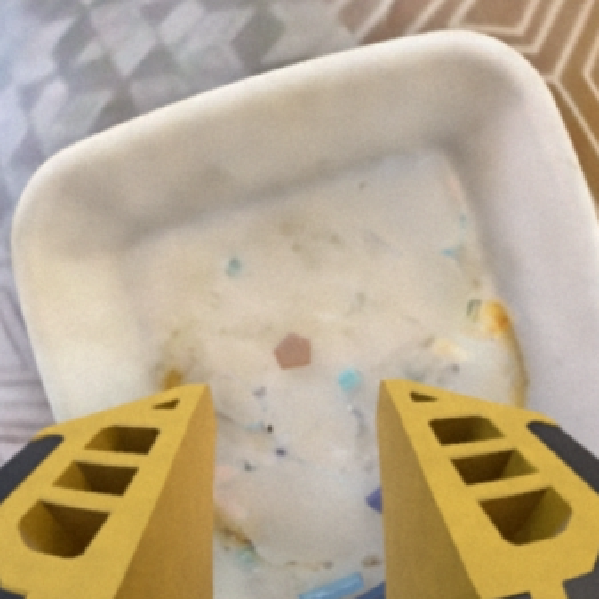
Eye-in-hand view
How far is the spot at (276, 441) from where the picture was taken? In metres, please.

0.120 metres

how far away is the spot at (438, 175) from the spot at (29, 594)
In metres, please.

0.125 metres

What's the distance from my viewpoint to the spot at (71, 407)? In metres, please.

0.100 metres

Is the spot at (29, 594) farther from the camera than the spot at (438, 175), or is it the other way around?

the spot at (438, 175)

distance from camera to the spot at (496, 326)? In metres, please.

0.119 metres

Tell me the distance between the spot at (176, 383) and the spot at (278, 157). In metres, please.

0.068 metres

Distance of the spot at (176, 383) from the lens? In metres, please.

0.119 metres

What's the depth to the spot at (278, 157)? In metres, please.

0.110 metres

